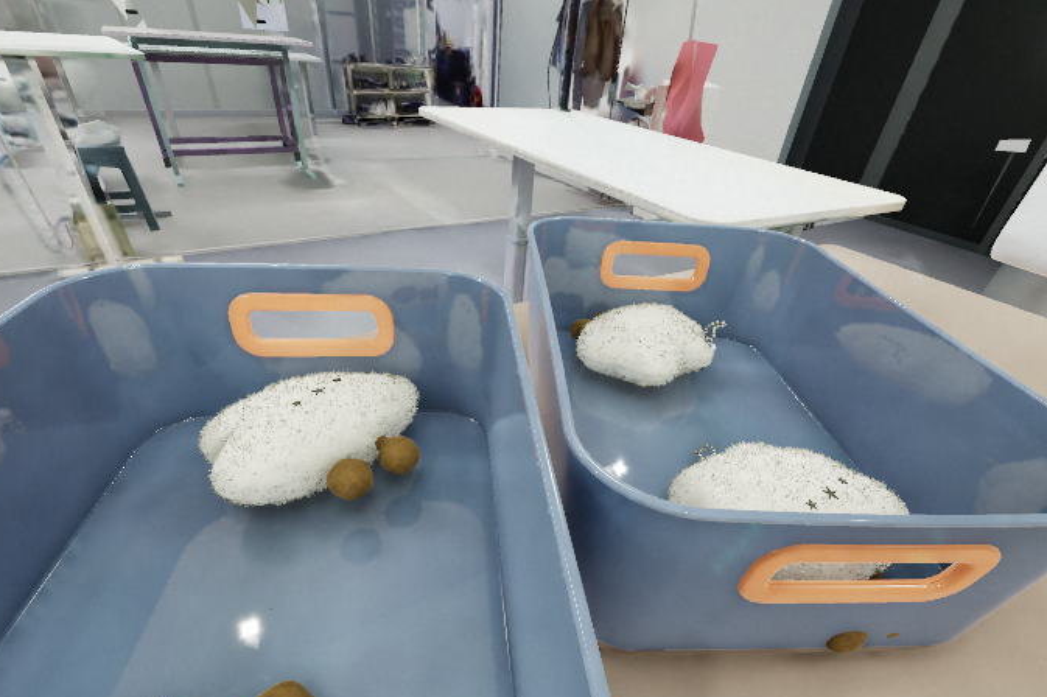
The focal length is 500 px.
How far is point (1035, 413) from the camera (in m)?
0.204
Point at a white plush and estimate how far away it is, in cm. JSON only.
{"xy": [647, 355], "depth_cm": 31.8}
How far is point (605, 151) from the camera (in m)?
1.203
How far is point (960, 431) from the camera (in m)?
0.234
